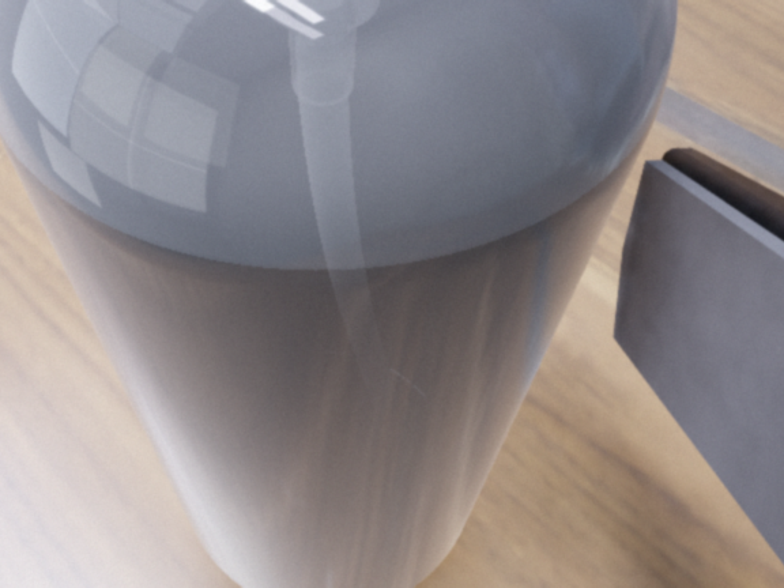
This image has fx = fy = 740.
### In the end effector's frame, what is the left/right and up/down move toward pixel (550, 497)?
6 centimeters to the right; 9 centimeters down

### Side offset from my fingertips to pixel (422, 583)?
3 centimeters to the right

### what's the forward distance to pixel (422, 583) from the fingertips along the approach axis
3 centimeters

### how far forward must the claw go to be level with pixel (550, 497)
5 centimeters

